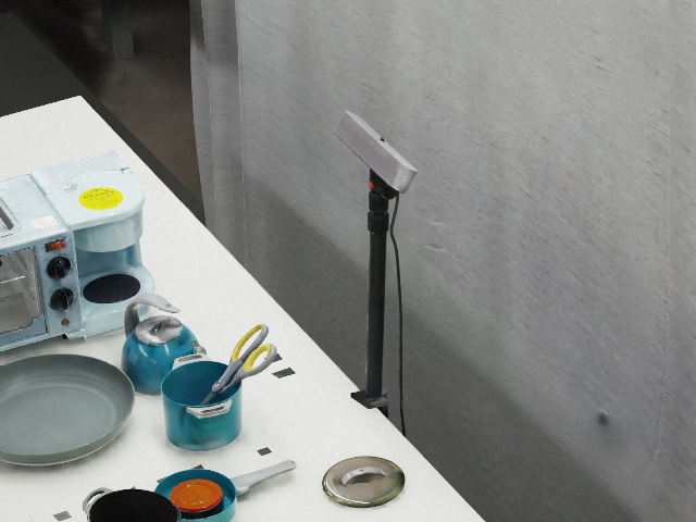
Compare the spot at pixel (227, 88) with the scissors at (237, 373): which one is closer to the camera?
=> The scissors at (237, 373).
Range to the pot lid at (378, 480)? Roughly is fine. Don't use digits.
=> Three hundred forty centimetres.
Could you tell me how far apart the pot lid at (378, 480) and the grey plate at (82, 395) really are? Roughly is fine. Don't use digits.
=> Forty-nine centimetres.
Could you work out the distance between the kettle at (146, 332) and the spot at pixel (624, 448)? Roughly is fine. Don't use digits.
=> Seventy-three centimetres.
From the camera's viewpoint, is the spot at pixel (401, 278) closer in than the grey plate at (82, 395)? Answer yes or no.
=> No.
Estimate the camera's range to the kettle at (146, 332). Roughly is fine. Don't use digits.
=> Three hundred sixty-two centimetres.
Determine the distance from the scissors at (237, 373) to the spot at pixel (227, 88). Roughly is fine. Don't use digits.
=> One hundred twenty centimetres.
